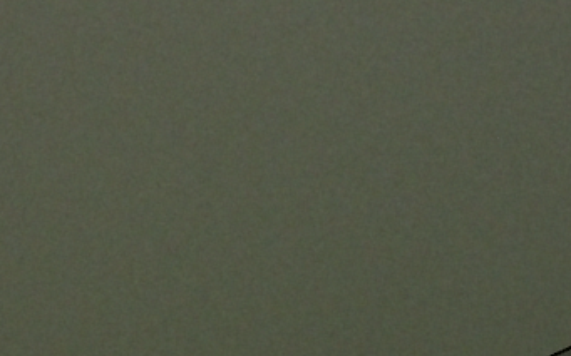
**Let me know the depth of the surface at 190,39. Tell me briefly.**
63.8 cm, roughly.

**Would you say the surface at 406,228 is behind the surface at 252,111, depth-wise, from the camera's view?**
Yes

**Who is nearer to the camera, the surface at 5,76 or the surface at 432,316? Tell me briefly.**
The surface at 5,76 sits closer.

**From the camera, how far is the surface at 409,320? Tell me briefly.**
About 93.8 cm.

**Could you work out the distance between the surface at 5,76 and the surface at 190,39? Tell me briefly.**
Somewhere around 13.1 cm.

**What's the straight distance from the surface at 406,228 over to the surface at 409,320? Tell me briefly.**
Roughly 13.8 cm in a straight line.

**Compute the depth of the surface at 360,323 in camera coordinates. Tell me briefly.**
It's 90.9 cm away.

